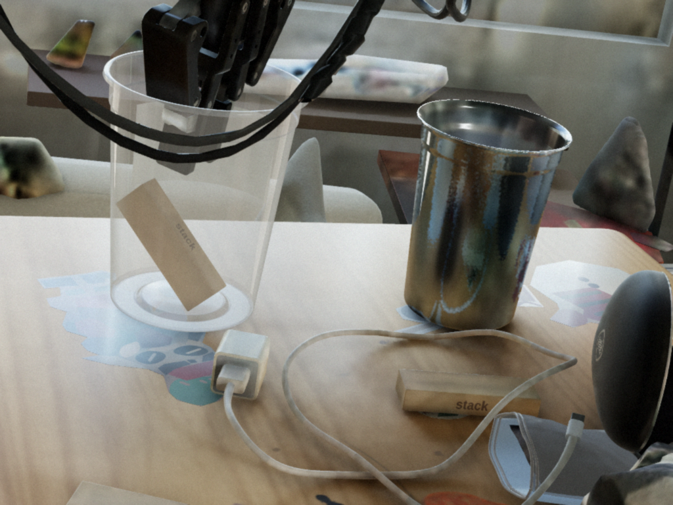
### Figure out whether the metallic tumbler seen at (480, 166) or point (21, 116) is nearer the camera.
metallic tumbler seen at (480, 166)

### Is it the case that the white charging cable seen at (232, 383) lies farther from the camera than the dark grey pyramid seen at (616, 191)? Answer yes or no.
No.

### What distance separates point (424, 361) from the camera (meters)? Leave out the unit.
0.83

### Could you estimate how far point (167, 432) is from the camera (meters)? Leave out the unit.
0.72

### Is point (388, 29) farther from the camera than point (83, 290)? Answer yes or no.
Yes.

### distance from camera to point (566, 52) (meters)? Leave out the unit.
2.66

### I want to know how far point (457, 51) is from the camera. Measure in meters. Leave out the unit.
2.62

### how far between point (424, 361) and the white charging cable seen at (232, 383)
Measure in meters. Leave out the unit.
0.14

